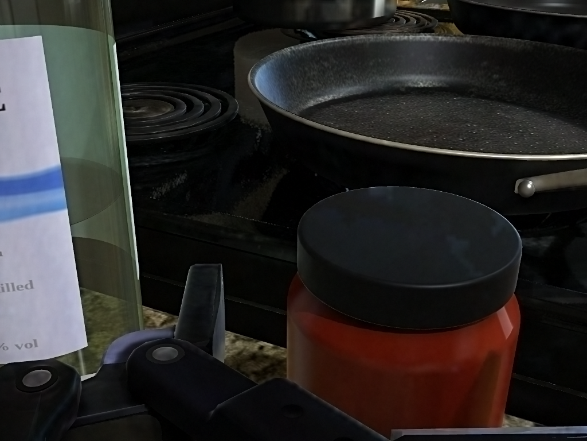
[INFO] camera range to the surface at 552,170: 324 millimeters
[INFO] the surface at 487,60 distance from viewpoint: 552 millimeters
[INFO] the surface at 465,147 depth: 444 millimeters
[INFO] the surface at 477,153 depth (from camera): 317 millimeters
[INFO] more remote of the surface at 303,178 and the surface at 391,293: The surface at 303,178
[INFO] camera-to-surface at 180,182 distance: 428 millimeters
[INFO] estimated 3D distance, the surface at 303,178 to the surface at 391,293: 257 millimeters
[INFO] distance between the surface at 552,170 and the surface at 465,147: 123 millimeters
